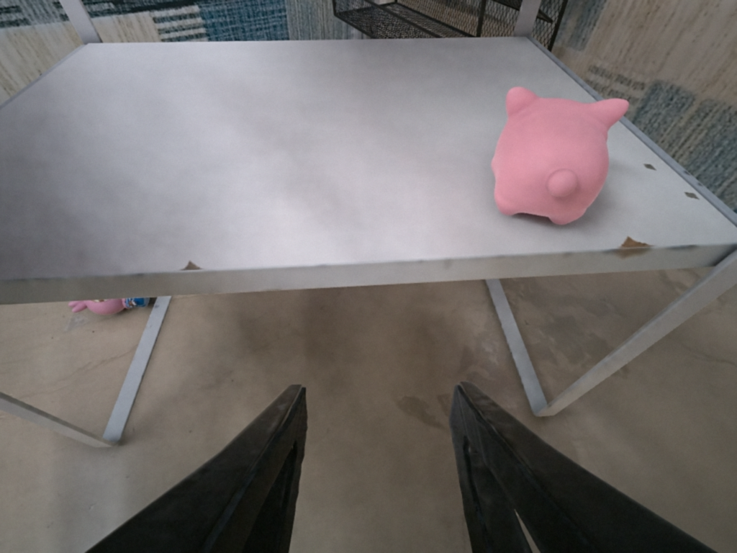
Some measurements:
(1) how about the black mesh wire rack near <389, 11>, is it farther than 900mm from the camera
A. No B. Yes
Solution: A
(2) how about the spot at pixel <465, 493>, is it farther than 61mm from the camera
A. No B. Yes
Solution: B
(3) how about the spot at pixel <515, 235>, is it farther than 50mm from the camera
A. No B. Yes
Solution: B
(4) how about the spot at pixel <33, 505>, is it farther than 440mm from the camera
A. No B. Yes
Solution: A
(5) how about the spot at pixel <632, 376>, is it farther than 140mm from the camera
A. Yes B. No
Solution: A
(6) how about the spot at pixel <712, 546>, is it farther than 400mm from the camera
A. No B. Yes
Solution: A
